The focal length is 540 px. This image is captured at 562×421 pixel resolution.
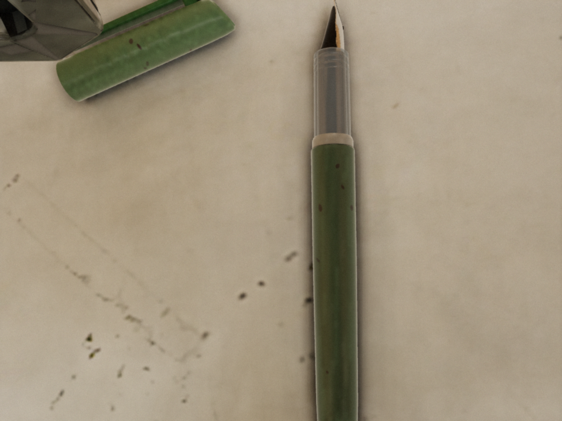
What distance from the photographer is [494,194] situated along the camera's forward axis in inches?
5.83

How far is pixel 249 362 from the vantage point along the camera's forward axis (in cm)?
15.5

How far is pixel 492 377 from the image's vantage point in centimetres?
14.1

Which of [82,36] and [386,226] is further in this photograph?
[386,226]

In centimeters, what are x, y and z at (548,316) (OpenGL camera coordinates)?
(7.0, -2.8, -14.1)

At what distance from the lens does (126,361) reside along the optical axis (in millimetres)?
162

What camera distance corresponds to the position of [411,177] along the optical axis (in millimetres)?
153

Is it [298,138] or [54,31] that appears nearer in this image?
[54,31]

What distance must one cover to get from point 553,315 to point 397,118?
6.8 cm

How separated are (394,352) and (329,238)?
0.036 metres

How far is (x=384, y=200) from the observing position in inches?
6.05

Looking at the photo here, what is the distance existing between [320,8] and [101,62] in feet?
0.226

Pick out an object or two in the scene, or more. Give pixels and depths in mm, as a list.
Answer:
- green pen cap [117, 63]: 164 mm

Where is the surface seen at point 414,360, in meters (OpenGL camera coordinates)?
(0.036, -0.041, -0.146)

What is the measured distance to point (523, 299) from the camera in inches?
5.62

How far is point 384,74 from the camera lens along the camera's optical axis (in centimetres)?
15.9

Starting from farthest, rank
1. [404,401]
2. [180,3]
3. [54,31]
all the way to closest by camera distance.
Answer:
1. [180,3]
2. [404,401]
3. [54,31]

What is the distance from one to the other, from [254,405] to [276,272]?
38 millimetres
